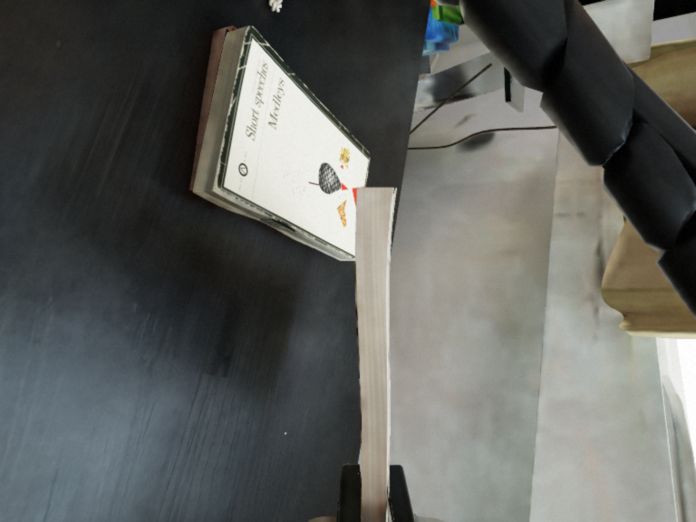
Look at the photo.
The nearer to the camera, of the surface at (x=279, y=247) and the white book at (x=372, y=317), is the white book at (x=372, y=317).
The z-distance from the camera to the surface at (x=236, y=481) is 0.30 m.
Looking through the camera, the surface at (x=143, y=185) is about 0.23 m away.
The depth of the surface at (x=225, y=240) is 0.29 m.
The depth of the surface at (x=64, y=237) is 0.20 m.
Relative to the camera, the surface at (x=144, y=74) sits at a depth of 0.23 m.
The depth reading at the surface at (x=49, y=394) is 0.19 m.
